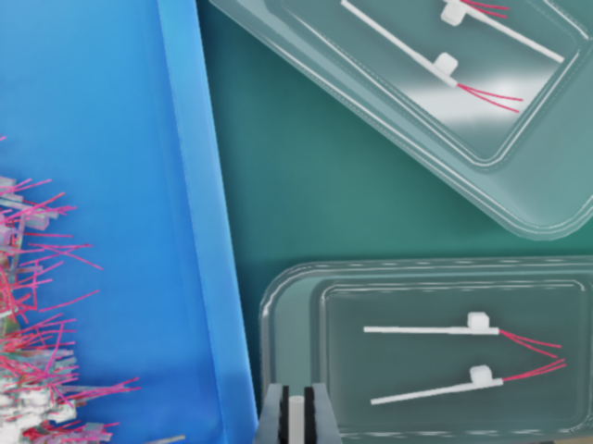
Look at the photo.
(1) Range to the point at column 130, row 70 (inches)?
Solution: 10.3in
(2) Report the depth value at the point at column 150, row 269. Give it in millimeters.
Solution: 271mm
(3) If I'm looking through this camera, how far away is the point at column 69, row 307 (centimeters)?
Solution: 27.4cm
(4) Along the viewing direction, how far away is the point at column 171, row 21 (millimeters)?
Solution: 225mm
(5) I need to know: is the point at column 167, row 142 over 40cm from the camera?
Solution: no
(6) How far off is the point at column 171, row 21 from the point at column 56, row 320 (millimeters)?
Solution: 148mm
